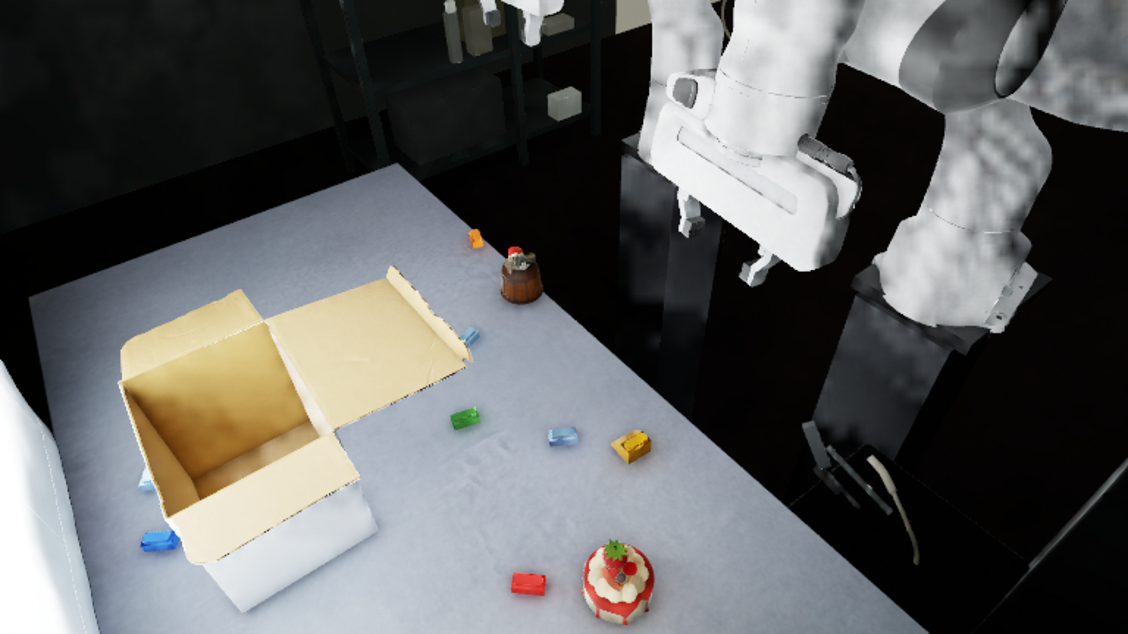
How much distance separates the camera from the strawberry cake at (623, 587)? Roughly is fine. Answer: 60 cm.
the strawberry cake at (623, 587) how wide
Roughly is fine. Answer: 6 cm.
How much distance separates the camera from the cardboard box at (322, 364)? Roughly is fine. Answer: 64 cm.
